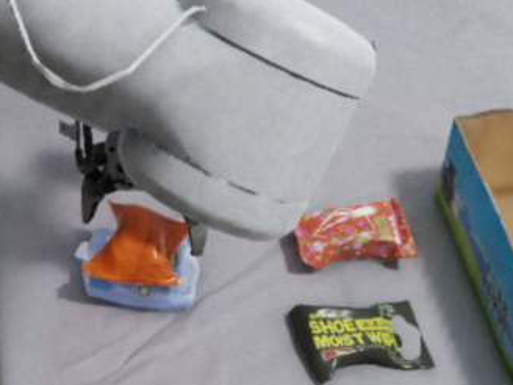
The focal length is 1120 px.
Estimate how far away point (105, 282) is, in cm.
103.1
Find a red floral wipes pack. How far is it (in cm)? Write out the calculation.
Location: (393, 237)
Edge pixels: (298, 244), (407, 226)
Apparent size = sqrt((407 - 298)**2 + (244 - 226)**2) = 110 px
True size ~ 11.3 cm
Depth = focal length * true size / apparent size = 1120 * 11.3 / 110 = 115.1 cm
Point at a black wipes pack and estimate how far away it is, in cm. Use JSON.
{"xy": [333, 335], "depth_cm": 103.4}
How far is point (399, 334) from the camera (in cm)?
106.8
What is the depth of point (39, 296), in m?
1.05
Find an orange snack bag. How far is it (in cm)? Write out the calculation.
Location: (129, 255)
Edge pixels: (130, 282), (141, 205)
Apparent size = sqrt((141 - 130)**2 + (282 - 205)**2) = 78 px
True size ~ 7.2 cm
Depth = focal length * true size / apparent size = 1120 * 7.2 / 78 = 103.4 cm
